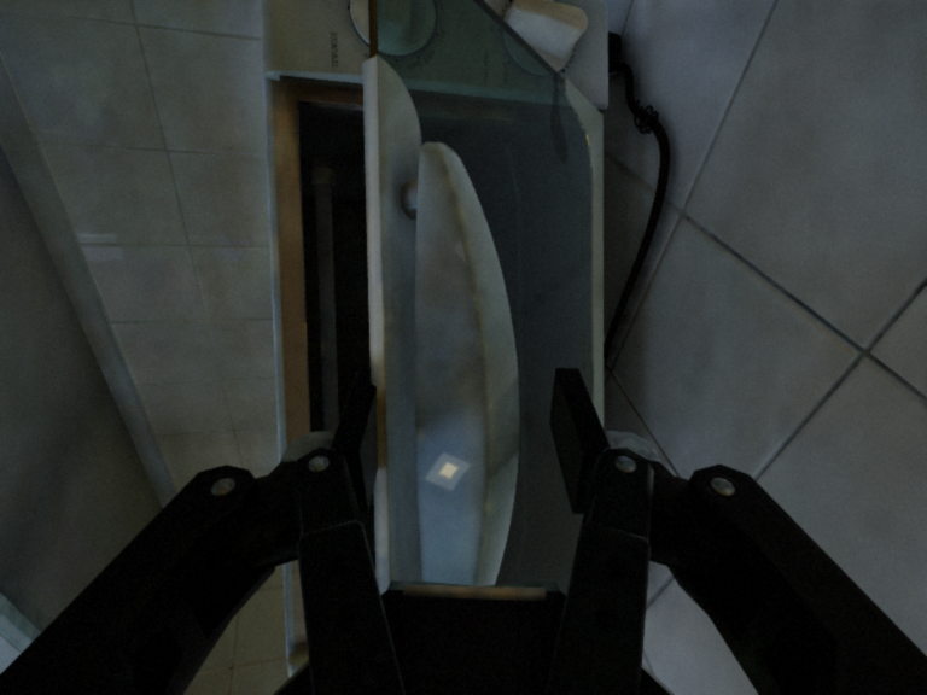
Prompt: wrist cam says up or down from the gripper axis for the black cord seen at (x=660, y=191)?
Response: up

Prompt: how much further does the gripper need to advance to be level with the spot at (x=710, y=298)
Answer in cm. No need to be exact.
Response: 8 cm

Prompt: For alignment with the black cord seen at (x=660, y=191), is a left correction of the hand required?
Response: no

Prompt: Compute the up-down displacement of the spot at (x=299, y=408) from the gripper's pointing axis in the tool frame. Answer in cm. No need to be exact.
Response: down by 6 cm

